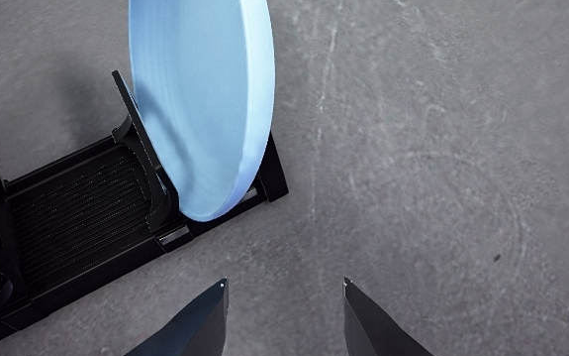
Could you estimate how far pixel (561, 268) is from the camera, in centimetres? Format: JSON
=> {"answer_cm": 31.0}
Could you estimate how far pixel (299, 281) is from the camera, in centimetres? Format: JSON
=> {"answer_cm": 33.3}
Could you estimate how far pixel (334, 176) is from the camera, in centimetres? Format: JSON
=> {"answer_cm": 37.5}
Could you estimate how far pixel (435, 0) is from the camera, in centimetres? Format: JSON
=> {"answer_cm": 46.6}
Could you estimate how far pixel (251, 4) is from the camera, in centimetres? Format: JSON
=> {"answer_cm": 23.2}
